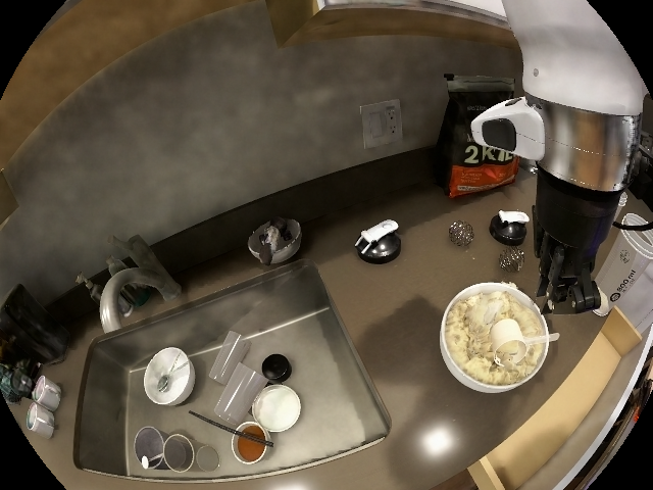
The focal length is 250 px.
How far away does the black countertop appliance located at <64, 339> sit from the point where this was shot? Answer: I'd estimate 421 mm.
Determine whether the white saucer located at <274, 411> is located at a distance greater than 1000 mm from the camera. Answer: no
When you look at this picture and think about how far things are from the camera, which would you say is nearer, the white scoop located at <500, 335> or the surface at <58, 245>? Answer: The white scoop located at <500, 335> is nearer.
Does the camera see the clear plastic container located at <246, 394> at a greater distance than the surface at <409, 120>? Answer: no
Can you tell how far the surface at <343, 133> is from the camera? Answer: The surface at <343, 133> sits about 556 mm away.
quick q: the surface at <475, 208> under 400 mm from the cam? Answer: no
